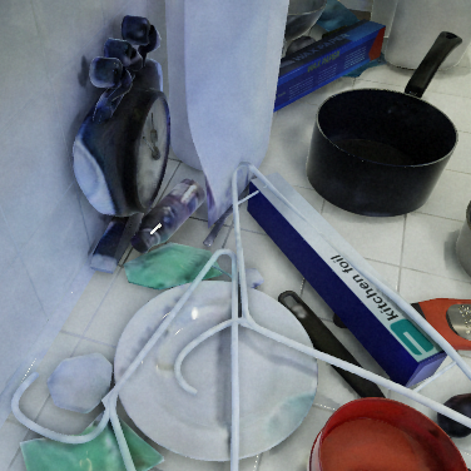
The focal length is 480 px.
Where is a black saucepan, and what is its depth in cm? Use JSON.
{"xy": [368, 142], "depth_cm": 76.0}
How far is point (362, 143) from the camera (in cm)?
75.8
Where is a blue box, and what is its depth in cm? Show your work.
Pixel: (305, 75)
Edges: (315, 42), (335, 79)
Apparent size = sqrt((335 - 315)^2 + (79 - 42)^2) = 42 px
Actual size: about 7.1 cm
Depth = focal length * actual size / apparent size = 480 * 7.1 / 42 = 81.1 cm
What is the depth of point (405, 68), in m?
0.900
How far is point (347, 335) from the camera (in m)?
0.543
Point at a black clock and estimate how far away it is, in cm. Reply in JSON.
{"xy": [114, 153], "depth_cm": 47.6}
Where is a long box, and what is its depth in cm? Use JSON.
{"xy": [381, 335], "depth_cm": 48.0}
